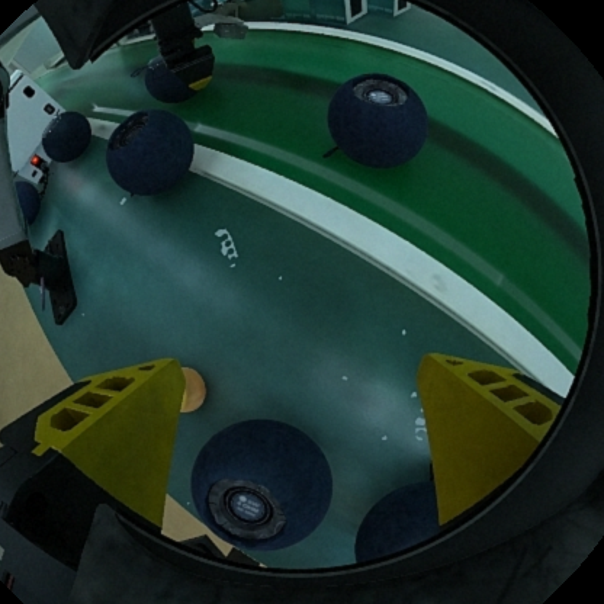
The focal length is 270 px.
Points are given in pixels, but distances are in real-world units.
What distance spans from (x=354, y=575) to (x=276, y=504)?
0.206m

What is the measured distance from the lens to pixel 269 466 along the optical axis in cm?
16.9

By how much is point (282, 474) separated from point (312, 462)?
0.031m

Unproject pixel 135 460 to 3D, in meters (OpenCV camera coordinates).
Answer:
(-0.048, 0.047, 0.059)

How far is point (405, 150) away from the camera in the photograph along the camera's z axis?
0.264 m

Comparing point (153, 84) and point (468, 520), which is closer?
point (468, 520)

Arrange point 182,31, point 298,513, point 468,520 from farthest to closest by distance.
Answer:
point 182,31 > point 298,513 > point 468,520

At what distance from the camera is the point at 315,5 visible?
359 mm

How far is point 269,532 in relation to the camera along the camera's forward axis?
0.519 feet

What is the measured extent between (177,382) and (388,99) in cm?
34.1

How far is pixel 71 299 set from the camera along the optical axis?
0.337 m

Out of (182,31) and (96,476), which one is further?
(182,31)

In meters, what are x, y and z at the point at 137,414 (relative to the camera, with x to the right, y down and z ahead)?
(-0.048, 0.033, 0.064)

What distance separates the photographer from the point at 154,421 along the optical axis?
0.073m

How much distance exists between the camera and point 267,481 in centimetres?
16.0

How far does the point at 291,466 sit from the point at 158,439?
131 millimetres

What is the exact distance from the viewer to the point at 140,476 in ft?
0.195
